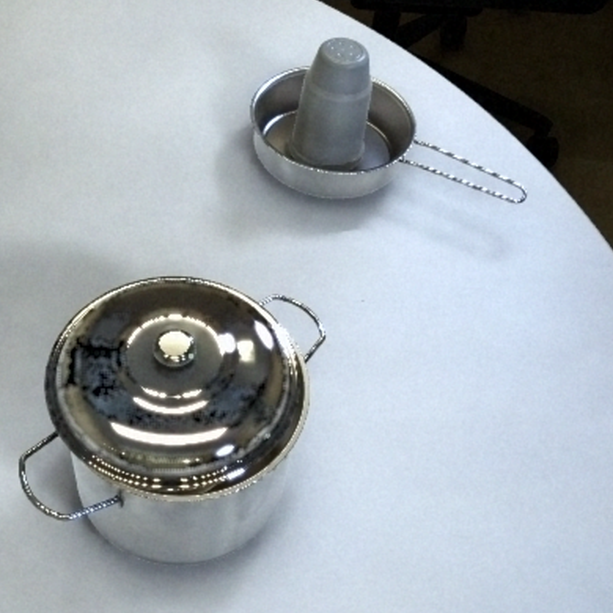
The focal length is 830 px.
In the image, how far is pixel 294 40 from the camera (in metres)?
0.574

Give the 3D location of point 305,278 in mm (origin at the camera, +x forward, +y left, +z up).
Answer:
(440, 1, 15)

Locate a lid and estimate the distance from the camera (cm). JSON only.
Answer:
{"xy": [203, 387], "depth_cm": 29.6}

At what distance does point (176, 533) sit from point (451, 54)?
1733 millimetres

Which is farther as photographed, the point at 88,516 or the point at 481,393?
the point at 481,393

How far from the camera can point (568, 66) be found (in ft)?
6.205

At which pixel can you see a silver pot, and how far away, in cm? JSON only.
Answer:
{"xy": [159, 527], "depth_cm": 30.4}

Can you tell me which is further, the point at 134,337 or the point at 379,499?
the point at 379,499

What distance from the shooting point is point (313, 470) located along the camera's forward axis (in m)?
0.372

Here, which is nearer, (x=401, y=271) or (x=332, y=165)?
(x=401, y=271)

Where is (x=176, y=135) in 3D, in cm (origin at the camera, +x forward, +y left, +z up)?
(49.7, 7.9, 10.4)

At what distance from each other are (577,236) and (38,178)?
31.1 centimetres

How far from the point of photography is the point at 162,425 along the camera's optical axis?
0.941 ft

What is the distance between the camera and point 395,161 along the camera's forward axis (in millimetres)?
466

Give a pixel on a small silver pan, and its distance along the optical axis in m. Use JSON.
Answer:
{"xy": [384, 159], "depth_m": 0.506}

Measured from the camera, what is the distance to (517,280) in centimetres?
45.8

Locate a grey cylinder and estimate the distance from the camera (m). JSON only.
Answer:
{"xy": [324, 93], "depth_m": 0.450}

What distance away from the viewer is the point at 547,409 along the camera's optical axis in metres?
0.408

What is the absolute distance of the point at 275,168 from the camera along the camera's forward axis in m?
0.473

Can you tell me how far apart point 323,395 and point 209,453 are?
11.8 cm

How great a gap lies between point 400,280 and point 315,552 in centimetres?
15.9
